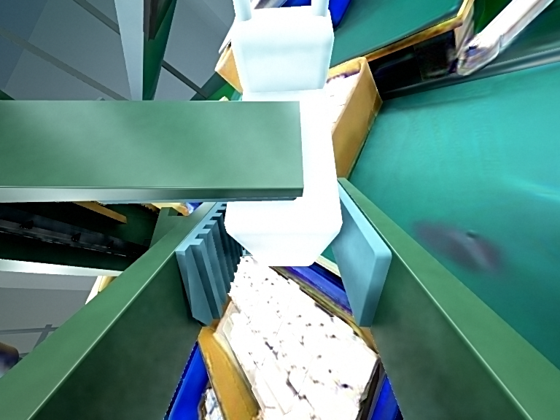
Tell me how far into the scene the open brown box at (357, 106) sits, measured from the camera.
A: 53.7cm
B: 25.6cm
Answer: B: 25.6cm
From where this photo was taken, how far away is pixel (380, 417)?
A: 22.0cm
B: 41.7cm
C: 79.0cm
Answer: A: 22.0cm
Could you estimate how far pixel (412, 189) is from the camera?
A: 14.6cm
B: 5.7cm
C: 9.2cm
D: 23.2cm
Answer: D: 23.2cm
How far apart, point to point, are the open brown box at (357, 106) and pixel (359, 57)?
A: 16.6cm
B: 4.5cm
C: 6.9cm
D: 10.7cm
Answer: C: 6.9cm
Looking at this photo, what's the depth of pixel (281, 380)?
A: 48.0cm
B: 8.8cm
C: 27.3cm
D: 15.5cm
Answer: C: 27.3cm
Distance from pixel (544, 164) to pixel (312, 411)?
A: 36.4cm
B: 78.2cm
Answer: A: 36.4cm
